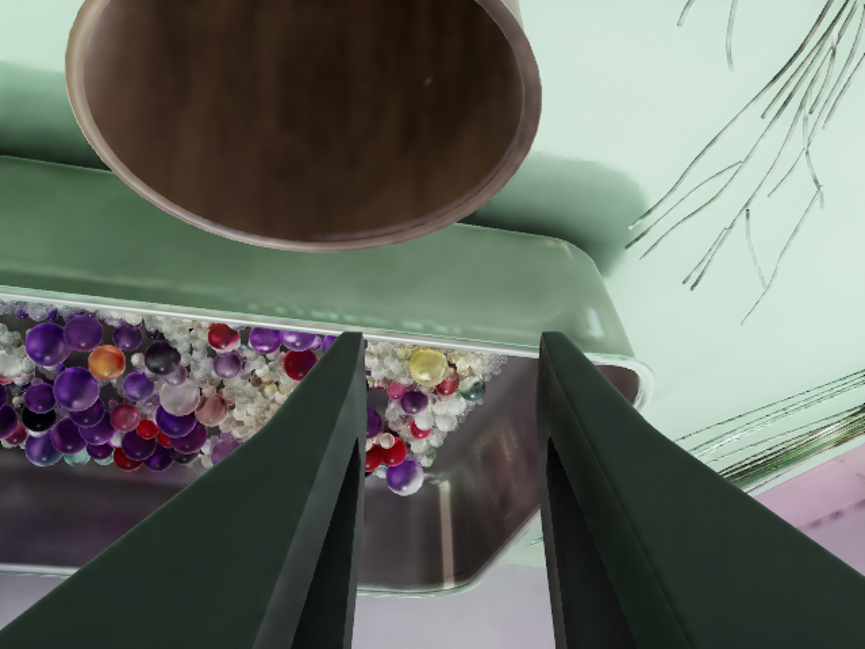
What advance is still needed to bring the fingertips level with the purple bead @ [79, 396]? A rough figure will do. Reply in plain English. Projected onto the approach axis, the distance from the fingertips to the purple bead @ [79, 396] comes to 13 cm.
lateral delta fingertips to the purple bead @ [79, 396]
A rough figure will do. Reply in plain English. The off-center distance of the purple bead @ [79, 396] from the gripper centerline is 12 cm left.
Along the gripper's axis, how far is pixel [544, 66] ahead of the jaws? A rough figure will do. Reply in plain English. The fingertips would come level with pixel [544, 66] after a forward move of 10 cm.
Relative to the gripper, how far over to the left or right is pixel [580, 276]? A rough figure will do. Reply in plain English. The TCP must translate sideways to align with pixel [580, 276], by 4 cm right.
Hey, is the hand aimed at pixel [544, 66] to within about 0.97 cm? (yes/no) no
